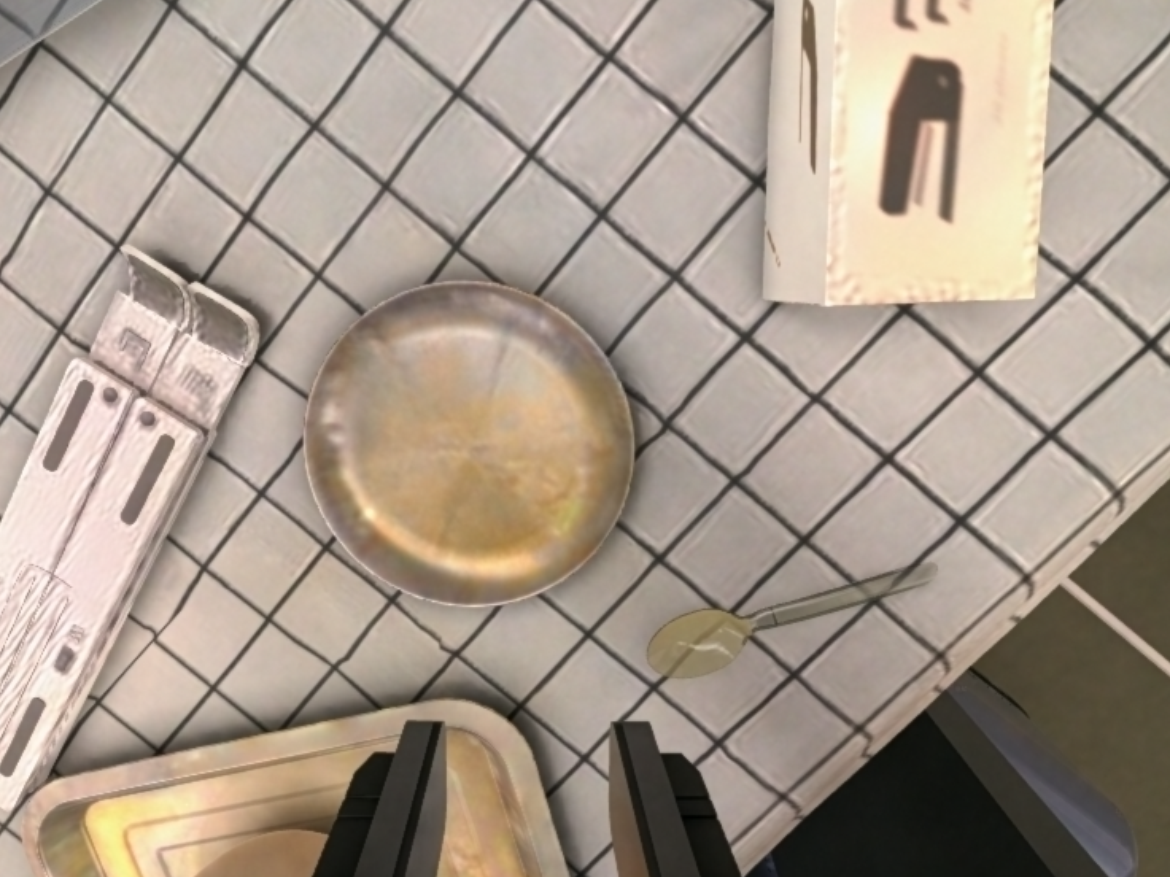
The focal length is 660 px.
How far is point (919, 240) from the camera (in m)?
0.202
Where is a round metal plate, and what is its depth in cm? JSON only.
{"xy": [503, 409], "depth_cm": 28.0}
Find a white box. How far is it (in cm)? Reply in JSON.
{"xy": [946, 178], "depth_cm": 19.9}
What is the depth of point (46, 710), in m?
0.305
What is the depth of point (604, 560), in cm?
29.0
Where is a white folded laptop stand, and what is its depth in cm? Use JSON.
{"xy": [61, 507], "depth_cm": 29.1}
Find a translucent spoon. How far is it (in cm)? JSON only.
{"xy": [700, 639], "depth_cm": 28.8}
